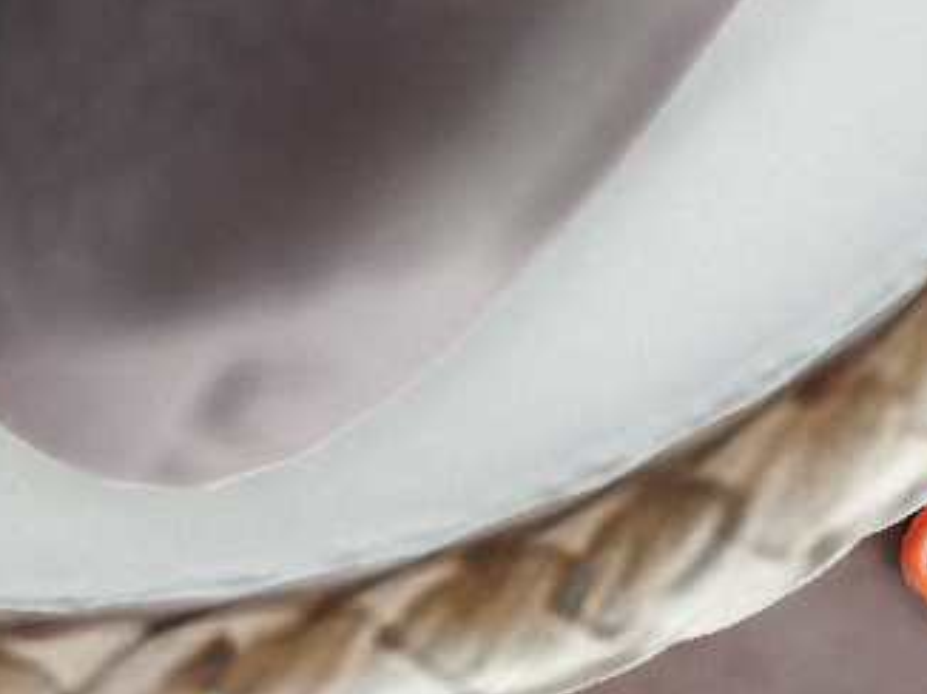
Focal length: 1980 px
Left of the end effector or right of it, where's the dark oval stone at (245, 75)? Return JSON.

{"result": "left"}

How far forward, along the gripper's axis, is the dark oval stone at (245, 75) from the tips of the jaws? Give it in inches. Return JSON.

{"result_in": 2.0}

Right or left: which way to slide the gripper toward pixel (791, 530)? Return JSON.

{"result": "right"}

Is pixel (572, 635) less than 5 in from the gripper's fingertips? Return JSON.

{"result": true}

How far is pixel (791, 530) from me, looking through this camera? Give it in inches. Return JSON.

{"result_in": 6.8}

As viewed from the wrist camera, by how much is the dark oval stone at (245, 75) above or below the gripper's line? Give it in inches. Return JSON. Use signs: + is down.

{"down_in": -0.6}

